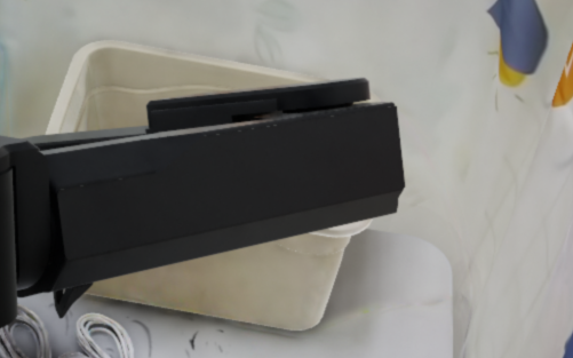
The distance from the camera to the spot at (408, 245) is 1.79 m.
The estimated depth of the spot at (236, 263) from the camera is 1.61 m.
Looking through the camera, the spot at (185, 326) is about 1.66 m away.
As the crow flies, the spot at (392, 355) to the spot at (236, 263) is 0.19 m.
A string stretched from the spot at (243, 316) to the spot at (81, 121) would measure 0.25 m.
